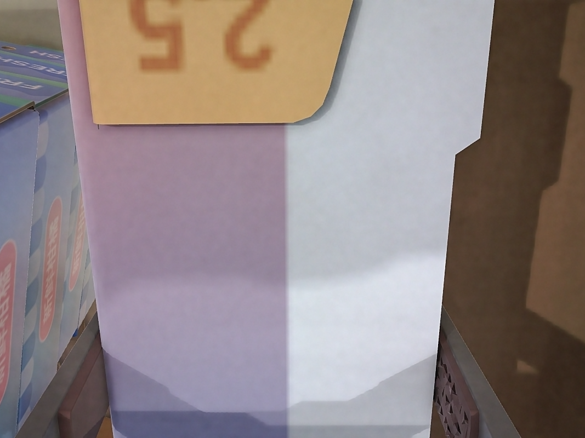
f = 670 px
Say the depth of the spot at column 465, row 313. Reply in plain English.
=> From the viewpoint of this photo, the spot at column 465, row 313 is 276 mm away.
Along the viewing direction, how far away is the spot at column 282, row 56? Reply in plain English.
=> In this image, the depth of the spot at column 282, row 56 is roughly 146 mm.
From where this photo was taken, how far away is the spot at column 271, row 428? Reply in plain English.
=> The spot at column 271, row 428 lies at roughly 188 mm from the camera.
